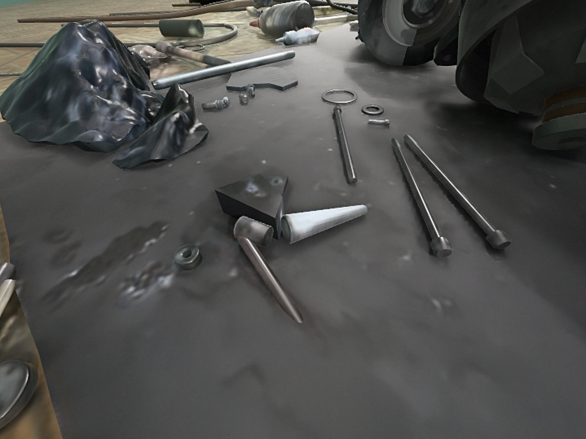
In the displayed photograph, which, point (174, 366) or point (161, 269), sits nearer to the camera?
point (174, 366)

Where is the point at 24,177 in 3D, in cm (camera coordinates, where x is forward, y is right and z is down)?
(16.8, -19.1, -3.0)

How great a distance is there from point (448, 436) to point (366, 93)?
269 millimetres

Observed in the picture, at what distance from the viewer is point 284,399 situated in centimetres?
6.9

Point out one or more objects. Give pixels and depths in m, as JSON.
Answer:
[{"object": "small black bag", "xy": [171, 119], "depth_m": 0.177}, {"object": "grey angular block", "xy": [263, 208], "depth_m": 0.116}, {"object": "black plastic bag", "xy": [52, 103], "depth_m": 0.193}, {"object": "silver-white tapered cylinder", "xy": [294, 224], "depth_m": 0.115}]

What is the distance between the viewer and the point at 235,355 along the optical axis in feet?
0.264

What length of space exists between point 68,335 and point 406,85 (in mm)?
335

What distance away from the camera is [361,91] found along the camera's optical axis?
25.8 centimetres

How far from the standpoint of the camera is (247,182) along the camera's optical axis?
129 mm

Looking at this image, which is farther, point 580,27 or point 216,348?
point 580,27

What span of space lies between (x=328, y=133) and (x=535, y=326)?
165mm

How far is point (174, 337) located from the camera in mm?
88

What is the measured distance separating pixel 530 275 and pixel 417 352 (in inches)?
2.68

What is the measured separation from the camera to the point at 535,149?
175 millimetres

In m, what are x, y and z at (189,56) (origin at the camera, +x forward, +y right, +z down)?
(0.351, -0.153, -0.241)

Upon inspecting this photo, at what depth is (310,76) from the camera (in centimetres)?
29.6

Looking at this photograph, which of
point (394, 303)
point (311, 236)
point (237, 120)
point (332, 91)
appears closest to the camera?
point (394, 303)

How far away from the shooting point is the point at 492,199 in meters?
0.142
